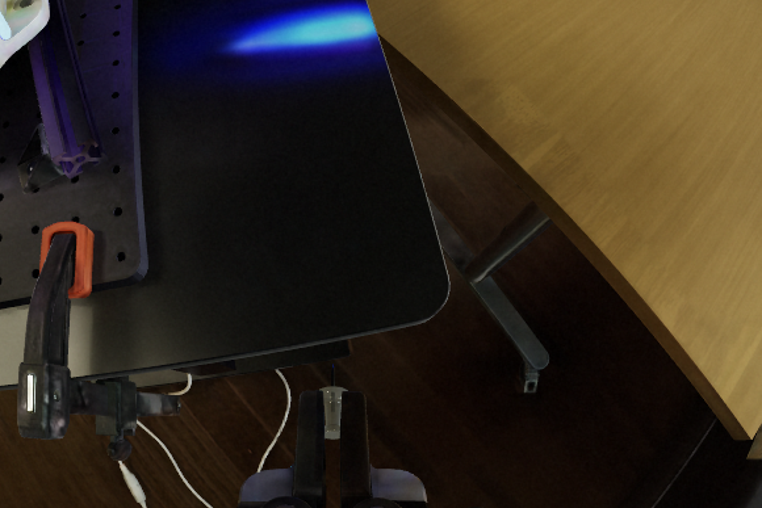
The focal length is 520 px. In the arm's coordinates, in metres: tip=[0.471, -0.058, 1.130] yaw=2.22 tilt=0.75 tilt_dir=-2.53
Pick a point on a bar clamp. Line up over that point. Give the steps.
Bar clamp: pixel (42, 380)
Going straight down, the gripper lands at: (318, 407)
Gap right in the picture ≈ -0.126 m
Gap up in the picture ≈ 0.008 m
Picture right, in the arm's axes = (cos(yaw), sin(yaw)) = (cos(2.22), sin(2.22)) = (-0.605, 0.797)
Picture up, in the arm's axes = (-sin(yaw), cos(yaw)) = (-0.797, -0.605)
Move = gap right × picture right + gap up × picture up = -0.126 × (-0.605, 0.797) + 0.008 × (-0.797, -0.605) = (0.070, -0.105) m
Goal = tip + move = (0.471, -0.058) + (0.070, -0.105) = (0.541, -0.163) m
Length of the move = √(0.070² + (-0.105)²) = 0.126 m
Lined up before moving (within 0.02 m)? 0.126 ≥ 0.02, so no
